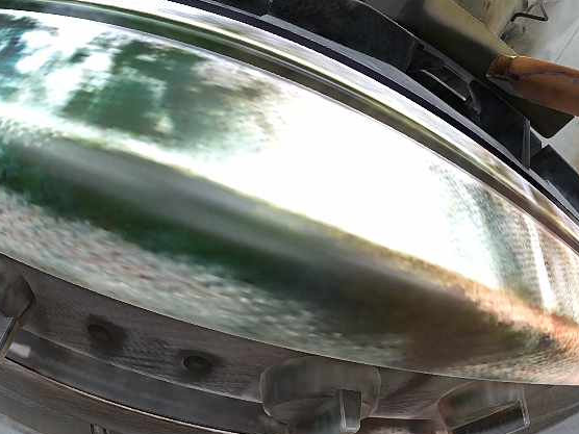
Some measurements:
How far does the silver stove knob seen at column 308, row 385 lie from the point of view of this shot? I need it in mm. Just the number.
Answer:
127
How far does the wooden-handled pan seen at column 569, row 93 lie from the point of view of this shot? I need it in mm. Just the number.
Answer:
104
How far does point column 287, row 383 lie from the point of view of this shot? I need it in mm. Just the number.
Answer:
132
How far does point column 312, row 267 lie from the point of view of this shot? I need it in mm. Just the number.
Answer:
67
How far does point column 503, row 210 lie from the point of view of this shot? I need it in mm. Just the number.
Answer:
104
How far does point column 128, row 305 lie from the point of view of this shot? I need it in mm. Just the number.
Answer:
118
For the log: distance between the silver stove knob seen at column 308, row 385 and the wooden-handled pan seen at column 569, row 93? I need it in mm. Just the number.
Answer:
180
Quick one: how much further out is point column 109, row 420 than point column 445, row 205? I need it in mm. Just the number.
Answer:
89
